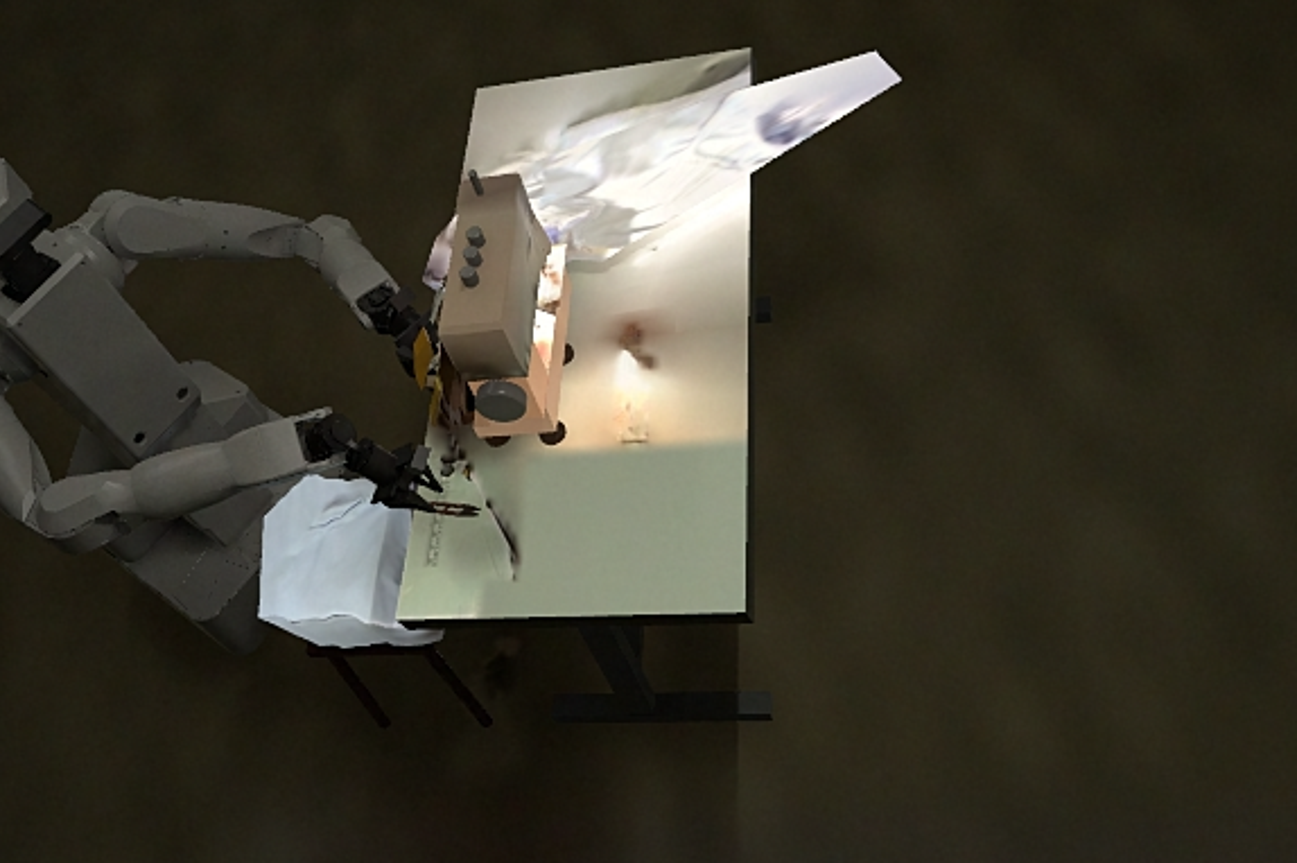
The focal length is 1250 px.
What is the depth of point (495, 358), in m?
1.941
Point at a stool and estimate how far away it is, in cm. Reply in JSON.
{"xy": [342, 665], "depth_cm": 253.6}
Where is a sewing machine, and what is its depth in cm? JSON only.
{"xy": [507, 367], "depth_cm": 195.9}
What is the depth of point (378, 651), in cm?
241.9
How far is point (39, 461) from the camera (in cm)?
212.8
